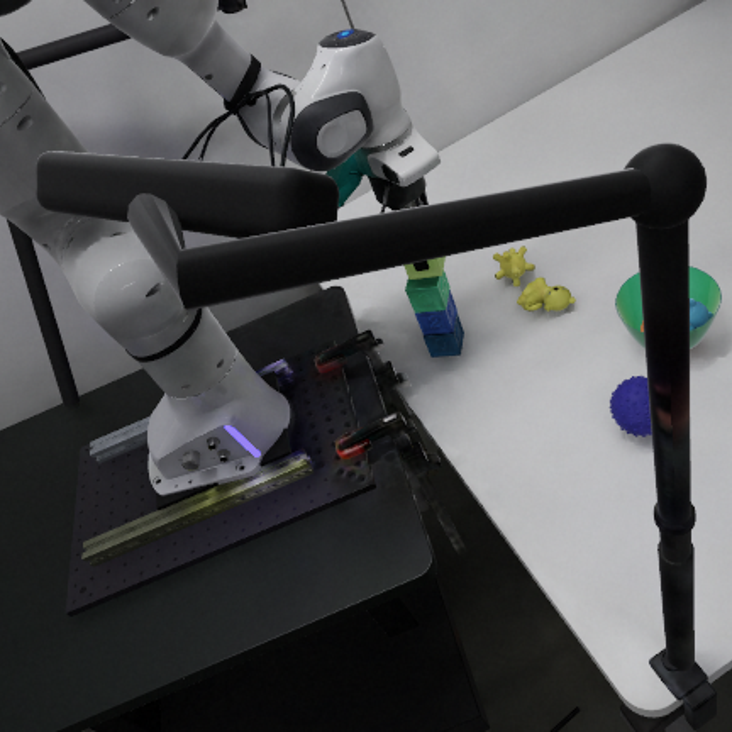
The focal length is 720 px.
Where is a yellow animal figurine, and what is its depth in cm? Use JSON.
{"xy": [553, 293], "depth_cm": 121.7}
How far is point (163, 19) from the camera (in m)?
0.703
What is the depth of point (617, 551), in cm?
93.4
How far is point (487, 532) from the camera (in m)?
1.840
